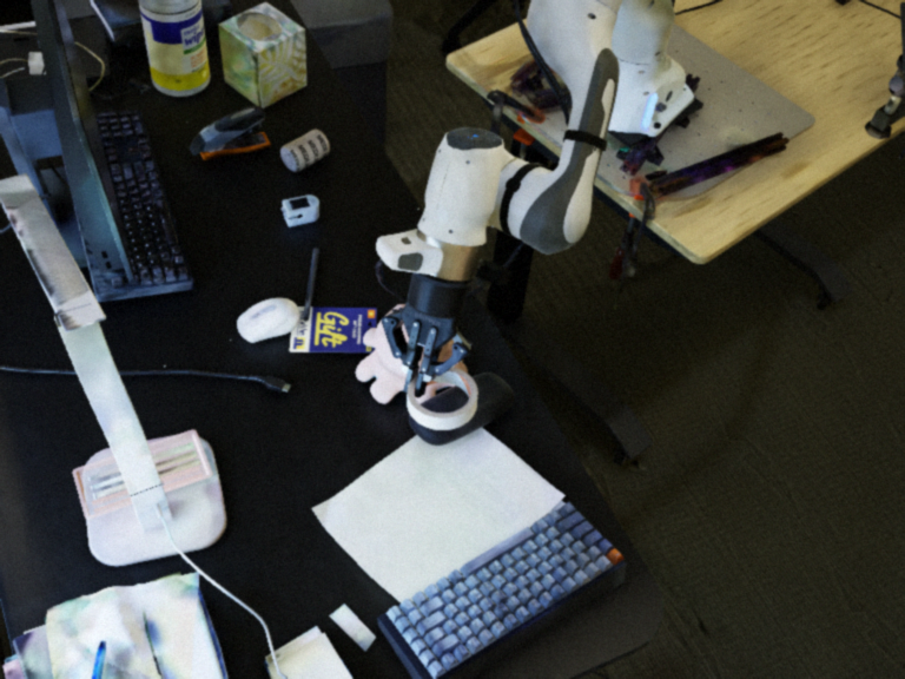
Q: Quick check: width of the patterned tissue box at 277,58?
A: ~0.16 metres
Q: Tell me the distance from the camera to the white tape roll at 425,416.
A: ~1.37 metres
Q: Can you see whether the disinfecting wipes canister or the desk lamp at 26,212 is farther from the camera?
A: the disinfecting wipes canister
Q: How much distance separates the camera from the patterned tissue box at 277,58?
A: ~1.93 metres
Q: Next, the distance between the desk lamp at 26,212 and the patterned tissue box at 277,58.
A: ~0.77 metres
